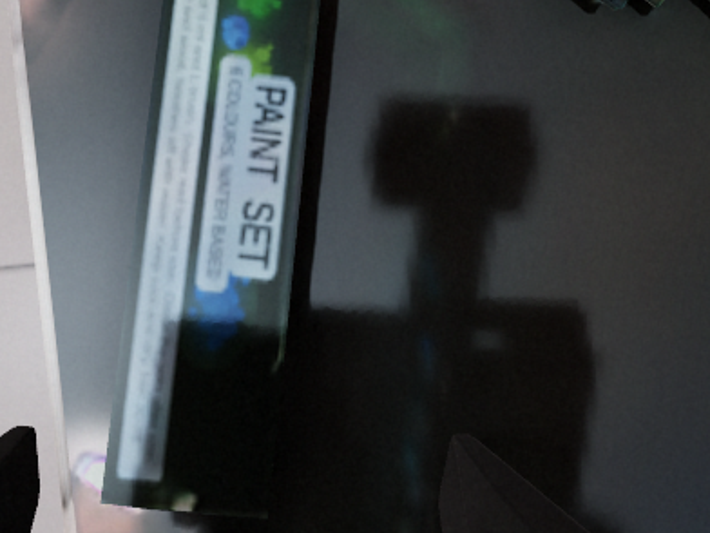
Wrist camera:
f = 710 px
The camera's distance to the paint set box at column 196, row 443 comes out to 183 millimetres.
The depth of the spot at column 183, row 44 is 181 millimetres.
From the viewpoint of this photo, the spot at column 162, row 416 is 181 millimetres away.
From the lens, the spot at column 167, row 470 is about 181 millimetres away.
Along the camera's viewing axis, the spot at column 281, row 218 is 186 millimetres out.
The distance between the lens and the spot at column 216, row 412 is 183 millimetres.
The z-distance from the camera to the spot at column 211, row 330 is 183 millimetres.
